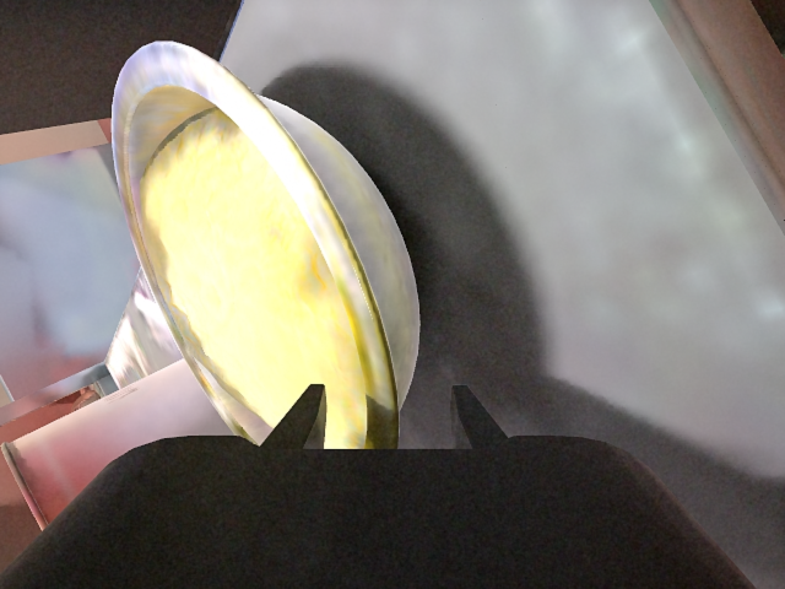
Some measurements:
- Give me the range from the camera to the surface at (217, 352). Answer in m. No need to be exact. Return JSON.
- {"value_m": 0.23}
- Robot self-check: advance 0.066 m in gripper direction; still short of the surface at (471, 26)? Return JSON.
- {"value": false}
- Does the surface at (217, 352) appear on the left or right relative to the tool tip? Return JSON.
- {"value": "left"}
- How far away along the pointing direction is the surface at (129, 187) from the gripper fingertips in m? No need to be exact. Return JSON.
- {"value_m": 0.10}
- The surface at (129, 187) is to the right of the end effector, true? Return JSON.
- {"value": false}
- What's the horizontal offset of the surface at (471, 26) from the tool tip in this view in m? No need to be exact. Return JSON. Use signs: + is left.
- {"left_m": -0.02}
